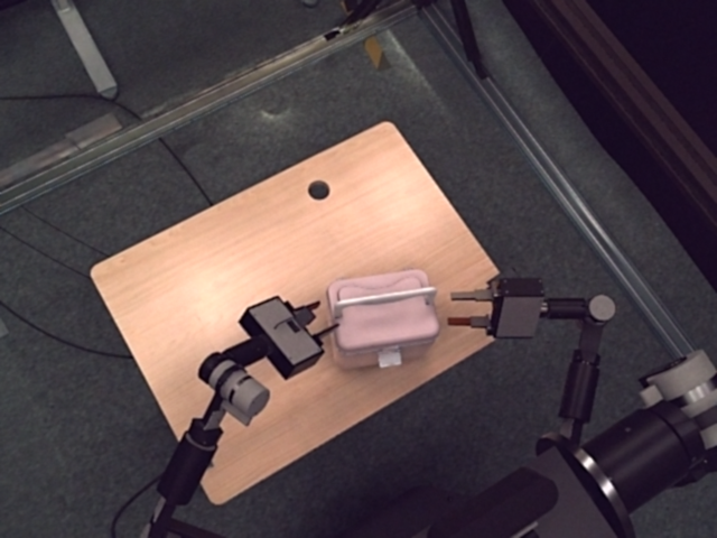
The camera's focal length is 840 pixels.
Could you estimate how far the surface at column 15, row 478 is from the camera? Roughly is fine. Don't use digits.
two hundred twenty-eight centimetres
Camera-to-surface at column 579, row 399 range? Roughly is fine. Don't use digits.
one hundred sixty-five centimetres
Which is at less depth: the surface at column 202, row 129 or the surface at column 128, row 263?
the surface at column 128, row 263
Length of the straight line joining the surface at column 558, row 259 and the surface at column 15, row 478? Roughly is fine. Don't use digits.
one hundred seventy centimetres
